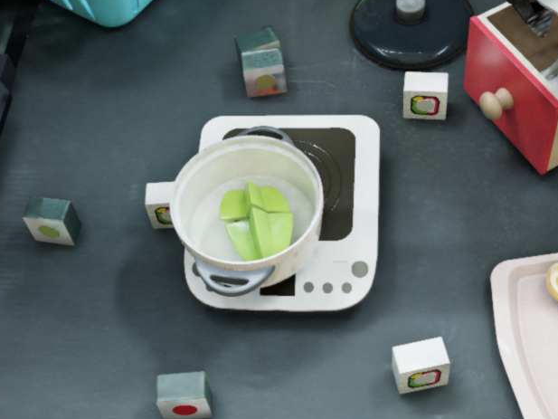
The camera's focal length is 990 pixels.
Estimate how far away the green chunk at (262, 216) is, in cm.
77.2
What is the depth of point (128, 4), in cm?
96.1
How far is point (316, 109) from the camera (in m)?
0.90
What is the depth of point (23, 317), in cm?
82.0
